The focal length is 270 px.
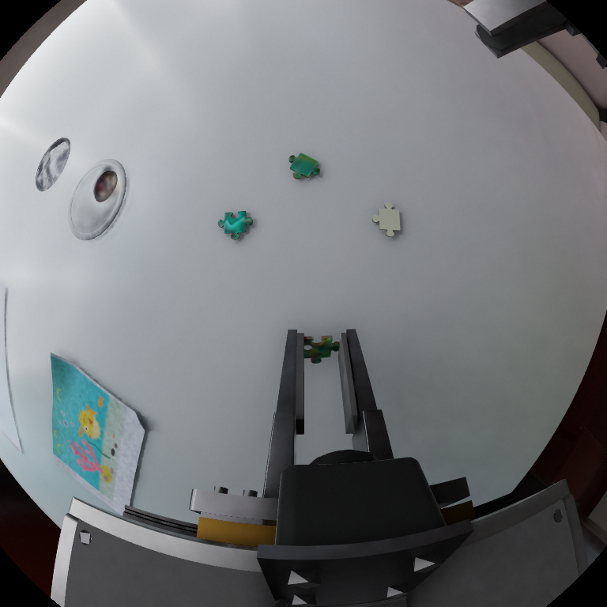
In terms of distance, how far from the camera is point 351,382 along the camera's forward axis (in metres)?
0.10

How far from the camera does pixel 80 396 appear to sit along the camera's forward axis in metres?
0.16

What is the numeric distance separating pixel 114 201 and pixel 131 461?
20.2cm

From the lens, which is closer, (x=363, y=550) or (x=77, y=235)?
(x=363, y=550)

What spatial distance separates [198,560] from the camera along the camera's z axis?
0.121ft

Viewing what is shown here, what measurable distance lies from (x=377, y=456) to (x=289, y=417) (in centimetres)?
3.0

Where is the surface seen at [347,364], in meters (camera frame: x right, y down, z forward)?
(0.017, 0.024, 0.102)

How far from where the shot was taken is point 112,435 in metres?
0.16

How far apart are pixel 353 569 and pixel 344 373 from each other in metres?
0.08

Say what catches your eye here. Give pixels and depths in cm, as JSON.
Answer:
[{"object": "round disc", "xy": [98, 194], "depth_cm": 16.1}, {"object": "printed cartoon picture sheet", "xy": [91, 431], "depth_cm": 15.8}]

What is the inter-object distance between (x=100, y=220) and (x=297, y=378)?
181 millimetres

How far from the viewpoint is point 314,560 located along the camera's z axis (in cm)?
2.0

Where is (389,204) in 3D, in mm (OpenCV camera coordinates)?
(52, -61, 150)

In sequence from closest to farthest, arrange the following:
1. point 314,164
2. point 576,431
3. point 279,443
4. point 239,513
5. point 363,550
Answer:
1. point 363,550
2. point 239,513
3. point 279,443
4. point 314,164
5. point 576,431

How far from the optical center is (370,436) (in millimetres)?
74

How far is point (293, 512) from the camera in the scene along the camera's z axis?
0.093 feet

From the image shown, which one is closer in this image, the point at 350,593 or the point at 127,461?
the point at 350,593

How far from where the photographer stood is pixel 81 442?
0.16m
